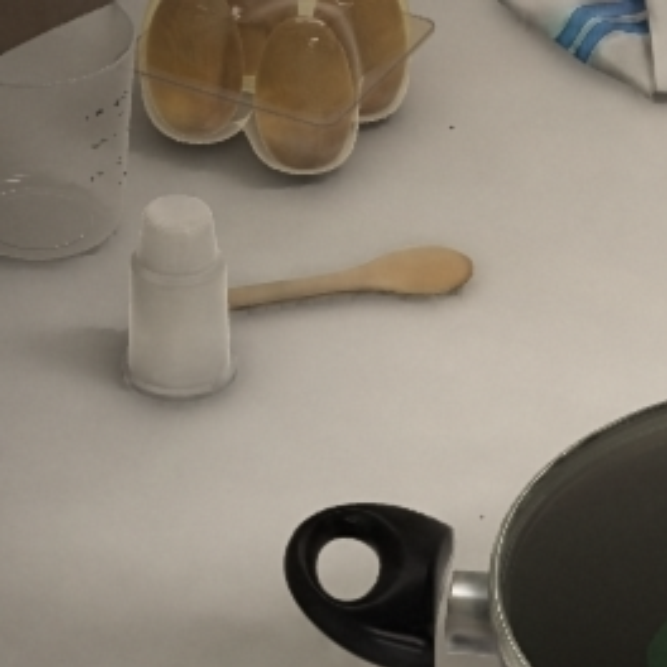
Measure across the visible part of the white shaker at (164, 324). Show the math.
True size ≈ 3.7 cm
Edges: (129, 324), (226, 324)
Apparent size = 226 − 129 = 97 px
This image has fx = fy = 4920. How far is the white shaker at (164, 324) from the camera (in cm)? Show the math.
Distance = focal length × true size / apparent size = 4920 × 3.7 / 97 = 187.7 cm
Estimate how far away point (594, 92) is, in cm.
208.5
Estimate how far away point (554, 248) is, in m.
1.98
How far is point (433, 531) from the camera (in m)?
1.64
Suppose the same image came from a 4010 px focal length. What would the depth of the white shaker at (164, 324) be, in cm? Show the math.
Distance = focal length × true size / apparent size = 4010 × 3.7 / 97 = 153.0 cm
